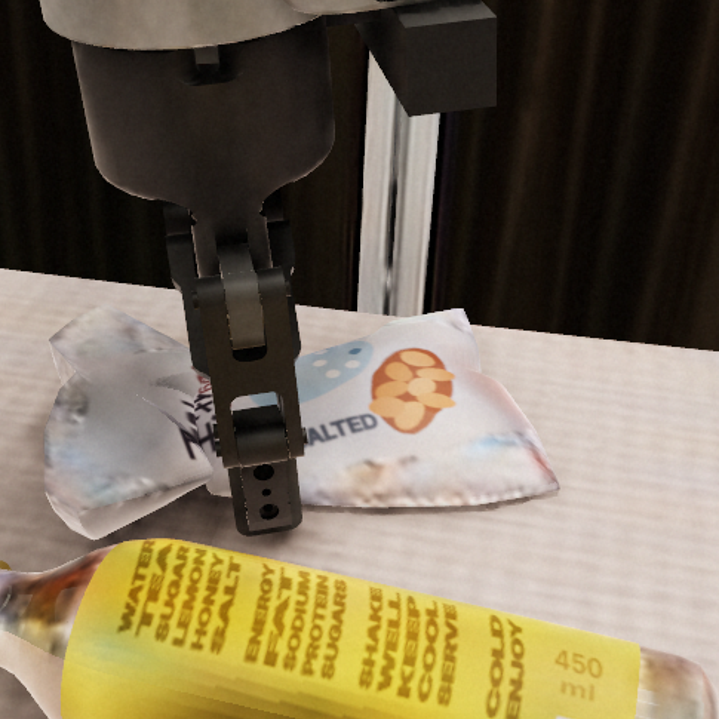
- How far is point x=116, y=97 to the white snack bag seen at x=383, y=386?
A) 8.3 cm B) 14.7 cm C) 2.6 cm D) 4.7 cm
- B)
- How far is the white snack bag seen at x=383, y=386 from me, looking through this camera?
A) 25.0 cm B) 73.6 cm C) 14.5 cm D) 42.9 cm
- D)
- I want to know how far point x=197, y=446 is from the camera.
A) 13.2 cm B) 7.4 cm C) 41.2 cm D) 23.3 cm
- C)
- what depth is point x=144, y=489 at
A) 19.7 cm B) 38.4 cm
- B)
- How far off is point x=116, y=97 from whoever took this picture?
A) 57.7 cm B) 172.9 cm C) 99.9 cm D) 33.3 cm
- D)
